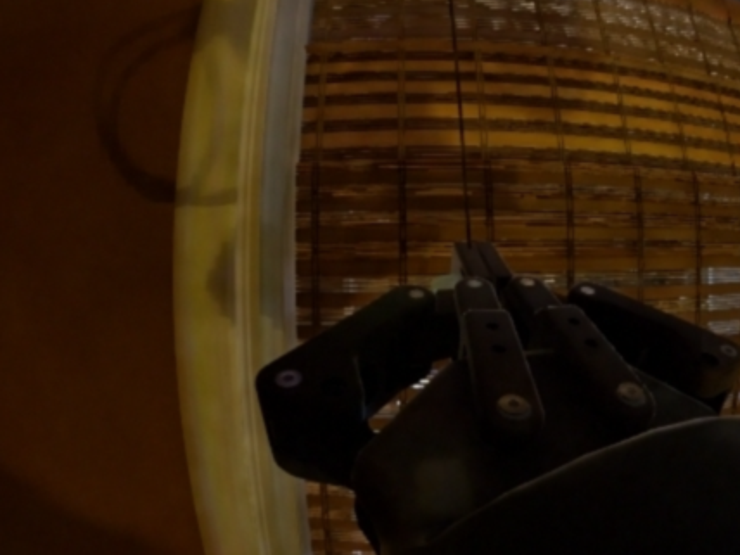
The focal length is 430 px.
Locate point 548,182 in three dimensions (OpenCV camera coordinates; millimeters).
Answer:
(106, -57, 234)

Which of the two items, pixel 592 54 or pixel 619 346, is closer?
pixel 619 346

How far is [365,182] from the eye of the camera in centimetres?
24.2

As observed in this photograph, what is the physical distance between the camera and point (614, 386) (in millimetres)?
73

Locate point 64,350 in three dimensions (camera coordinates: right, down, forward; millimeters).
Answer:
(-209, 50, 238)

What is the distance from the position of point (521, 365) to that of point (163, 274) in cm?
21.3

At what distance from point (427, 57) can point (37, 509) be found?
463mm

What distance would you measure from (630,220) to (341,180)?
18.1 centimetres

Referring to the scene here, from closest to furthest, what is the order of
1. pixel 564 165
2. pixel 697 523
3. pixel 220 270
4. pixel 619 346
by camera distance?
pixel 697 523
pixel 619 346
pixel 220 270
pixel 564 165

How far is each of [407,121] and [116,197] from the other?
0.191 metres

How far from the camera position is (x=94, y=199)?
23.5 cm

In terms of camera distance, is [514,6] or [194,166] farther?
[514,6]

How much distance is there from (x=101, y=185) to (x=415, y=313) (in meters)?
0.234

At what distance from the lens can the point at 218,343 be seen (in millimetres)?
209

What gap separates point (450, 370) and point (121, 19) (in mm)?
323

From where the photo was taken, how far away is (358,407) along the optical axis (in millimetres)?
82

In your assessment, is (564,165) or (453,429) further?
(564,165)

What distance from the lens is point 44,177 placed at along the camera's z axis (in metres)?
0.240

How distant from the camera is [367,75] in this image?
253 mm

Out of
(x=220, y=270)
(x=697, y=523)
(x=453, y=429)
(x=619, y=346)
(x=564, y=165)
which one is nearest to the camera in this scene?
(x=697, y=523)

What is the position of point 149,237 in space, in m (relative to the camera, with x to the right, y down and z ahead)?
(-0.132, -0.023, 0.231)

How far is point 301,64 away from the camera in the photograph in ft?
0.874

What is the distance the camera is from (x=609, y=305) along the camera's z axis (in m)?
0.109
